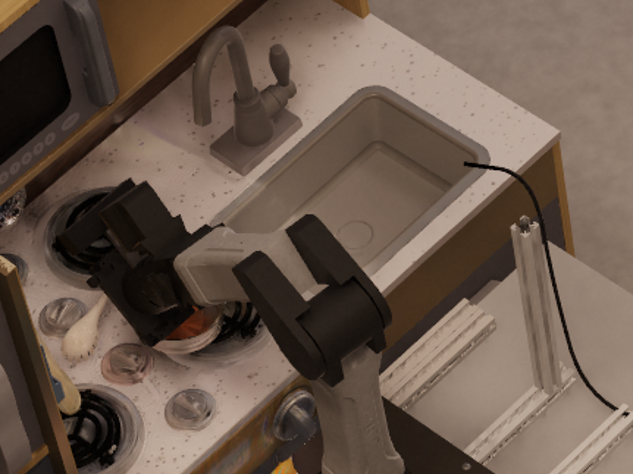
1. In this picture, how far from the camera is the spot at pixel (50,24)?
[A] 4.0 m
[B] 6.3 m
A
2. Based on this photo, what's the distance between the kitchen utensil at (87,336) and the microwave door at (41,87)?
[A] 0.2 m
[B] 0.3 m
B
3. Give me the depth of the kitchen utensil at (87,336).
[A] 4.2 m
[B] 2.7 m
A
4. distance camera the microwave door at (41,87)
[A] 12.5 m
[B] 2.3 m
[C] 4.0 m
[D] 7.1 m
C
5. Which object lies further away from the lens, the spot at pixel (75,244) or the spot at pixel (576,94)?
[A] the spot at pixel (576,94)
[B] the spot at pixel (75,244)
A
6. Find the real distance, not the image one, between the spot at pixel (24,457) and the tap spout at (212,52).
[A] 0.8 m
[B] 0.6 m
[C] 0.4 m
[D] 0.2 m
B
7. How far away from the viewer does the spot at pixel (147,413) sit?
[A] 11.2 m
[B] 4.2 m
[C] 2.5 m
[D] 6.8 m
B
